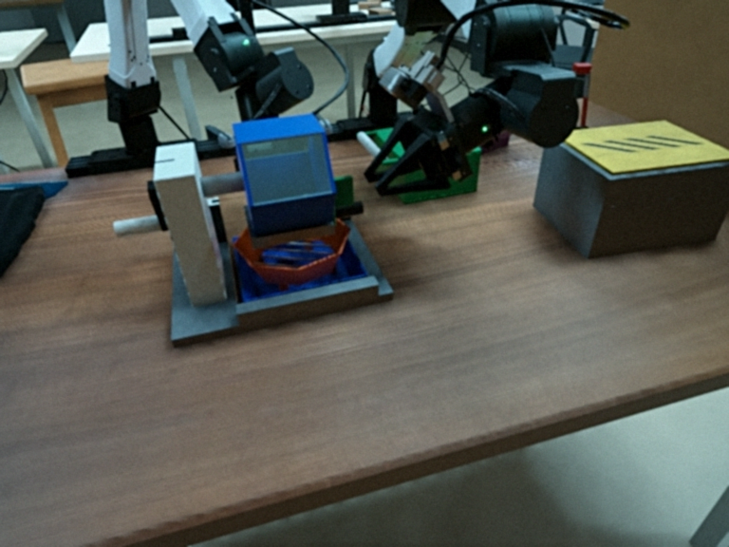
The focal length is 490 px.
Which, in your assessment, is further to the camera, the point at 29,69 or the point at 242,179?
the point at 29,69

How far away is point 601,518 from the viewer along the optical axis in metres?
1.11

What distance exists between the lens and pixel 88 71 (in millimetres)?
1629

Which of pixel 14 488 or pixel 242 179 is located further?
pixel 242 179

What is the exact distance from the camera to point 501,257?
664 millimetres

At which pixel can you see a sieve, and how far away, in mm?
[286,278], 580 mm

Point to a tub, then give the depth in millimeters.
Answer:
(647,218), 630 millimeters

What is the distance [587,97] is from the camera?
33.42 inches

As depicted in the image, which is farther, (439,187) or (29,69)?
(29,69)

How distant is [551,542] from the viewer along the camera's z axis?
1072 mm

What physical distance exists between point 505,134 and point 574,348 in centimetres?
55.7

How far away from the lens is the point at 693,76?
0.93m

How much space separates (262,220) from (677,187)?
50.8 centimetres

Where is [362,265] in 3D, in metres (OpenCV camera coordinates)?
(-0.003, -0.010, 0.609)

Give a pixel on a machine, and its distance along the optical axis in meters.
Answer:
(207, 291), 0.568 meters

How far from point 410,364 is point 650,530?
949 mm

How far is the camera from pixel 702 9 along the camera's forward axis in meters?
0.88

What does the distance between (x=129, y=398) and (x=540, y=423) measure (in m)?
0.40

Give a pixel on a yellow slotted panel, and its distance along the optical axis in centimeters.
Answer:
(652, 153), 62.9 centimeters

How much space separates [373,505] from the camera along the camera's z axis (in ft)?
3.78

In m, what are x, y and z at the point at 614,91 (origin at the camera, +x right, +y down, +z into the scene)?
(0.570, -0.414, 1.118)
